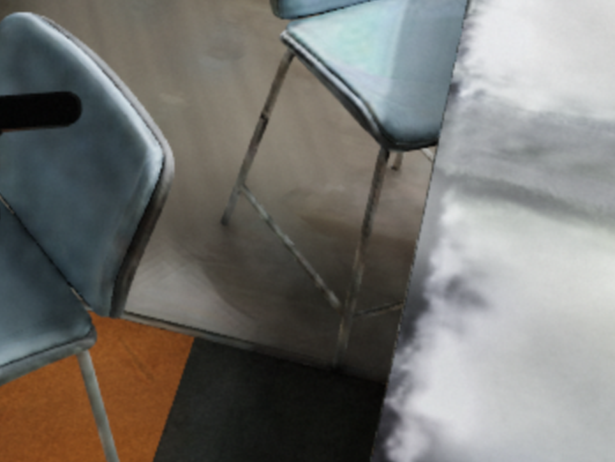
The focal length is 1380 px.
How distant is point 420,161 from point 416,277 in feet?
5.496

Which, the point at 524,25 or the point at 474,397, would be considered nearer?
the point at 474,397

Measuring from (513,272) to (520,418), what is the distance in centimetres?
24.0

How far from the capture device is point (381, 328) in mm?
2998

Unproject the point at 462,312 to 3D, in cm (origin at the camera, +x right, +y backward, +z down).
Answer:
(19.2, -172.8, 10.2)

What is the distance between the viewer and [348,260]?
3136 mm

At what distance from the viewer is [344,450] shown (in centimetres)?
275.4

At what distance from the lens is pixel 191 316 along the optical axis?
116.19 inches

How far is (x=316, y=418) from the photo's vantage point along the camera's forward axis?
2801 mm

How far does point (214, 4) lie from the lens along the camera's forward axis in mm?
3779

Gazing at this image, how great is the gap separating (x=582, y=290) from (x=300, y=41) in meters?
1.039

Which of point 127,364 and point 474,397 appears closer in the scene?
point 474,397

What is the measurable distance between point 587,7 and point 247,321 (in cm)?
106.9

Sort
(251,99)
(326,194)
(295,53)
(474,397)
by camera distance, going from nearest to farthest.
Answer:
(474,397) → (295,53) → (326,194) → (251,99)

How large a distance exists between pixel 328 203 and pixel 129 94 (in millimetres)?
1262

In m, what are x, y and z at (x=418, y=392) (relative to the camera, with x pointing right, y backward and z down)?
(0.129, -1.626, 0.188)

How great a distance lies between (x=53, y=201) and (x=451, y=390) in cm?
80.8

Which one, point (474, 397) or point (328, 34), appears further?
point (328, 34)

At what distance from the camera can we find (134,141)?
198.9 cm

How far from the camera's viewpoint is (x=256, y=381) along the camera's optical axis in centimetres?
284.9

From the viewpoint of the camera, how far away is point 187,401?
2.789m

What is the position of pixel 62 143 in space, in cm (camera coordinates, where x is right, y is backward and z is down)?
(-37.8, -212.1, -13.5)

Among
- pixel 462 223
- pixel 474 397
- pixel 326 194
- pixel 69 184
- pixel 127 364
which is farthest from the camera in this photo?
pixel 326 194
